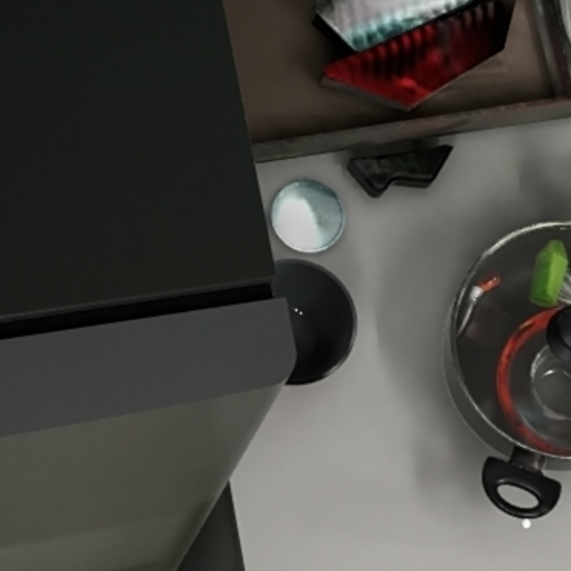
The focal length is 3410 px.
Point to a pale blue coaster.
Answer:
(317, 220)

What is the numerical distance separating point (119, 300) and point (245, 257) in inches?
4.10

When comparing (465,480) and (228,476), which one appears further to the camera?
(465,480)

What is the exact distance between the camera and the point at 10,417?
2569mm

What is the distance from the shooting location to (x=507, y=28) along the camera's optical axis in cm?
353.9

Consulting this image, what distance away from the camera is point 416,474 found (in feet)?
11.443

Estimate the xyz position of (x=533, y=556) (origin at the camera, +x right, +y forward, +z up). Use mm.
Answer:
(254, 3485, -277)

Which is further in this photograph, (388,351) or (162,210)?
(388,351)

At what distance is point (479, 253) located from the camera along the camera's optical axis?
11.668 feet

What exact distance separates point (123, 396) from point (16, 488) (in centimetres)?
22.3

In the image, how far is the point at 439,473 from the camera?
3.492 meters

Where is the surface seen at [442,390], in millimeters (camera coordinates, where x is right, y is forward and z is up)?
(162, 3514, -108)

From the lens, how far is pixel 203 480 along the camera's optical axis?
9.586 feet

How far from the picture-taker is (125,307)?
2620 millimetres

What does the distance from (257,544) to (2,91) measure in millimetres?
923

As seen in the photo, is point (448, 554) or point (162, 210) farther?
point (448, 554)

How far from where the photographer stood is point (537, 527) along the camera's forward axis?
349.3 cm

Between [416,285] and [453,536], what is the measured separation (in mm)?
266
